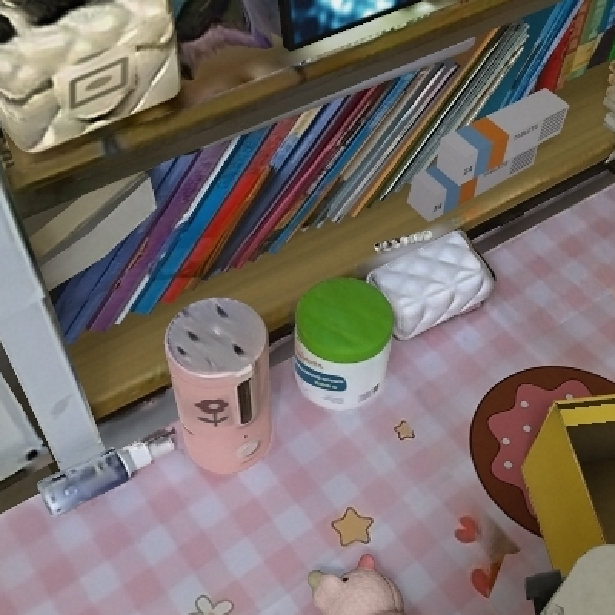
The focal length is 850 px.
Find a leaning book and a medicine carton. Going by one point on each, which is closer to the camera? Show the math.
Leaning book: pixel (286, 149), depth ≈ 77.1 cm
Medicine carton: pixel (471, 149), depth ≈ 86.0 cm
Depths: 77.1 < 86.0
Closer to the camera: leaning book
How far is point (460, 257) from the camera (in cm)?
86.8
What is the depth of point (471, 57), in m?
0.829
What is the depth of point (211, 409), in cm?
66.4
